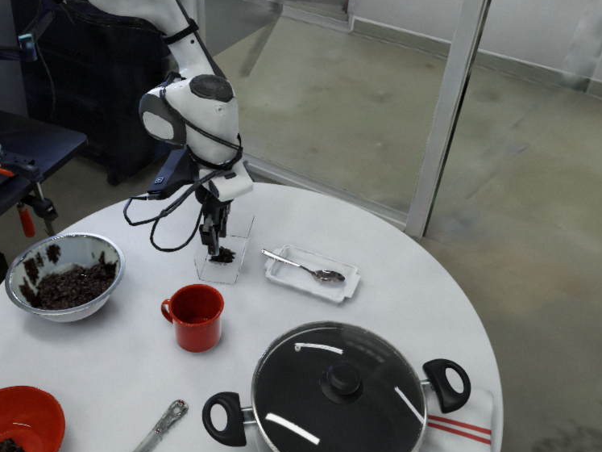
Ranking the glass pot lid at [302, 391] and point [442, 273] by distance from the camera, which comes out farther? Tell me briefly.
Point [442, 273], it's more distant.

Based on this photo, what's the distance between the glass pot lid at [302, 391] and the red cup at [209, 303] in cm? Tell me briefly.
Close to 28.7 cm.

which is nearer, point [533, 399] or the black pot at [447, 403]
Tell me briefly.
Looks like the black pot at [447, 403].

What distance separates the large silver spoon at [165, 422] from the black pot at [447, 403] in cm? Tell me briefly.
My estimate is 41.9 cm.

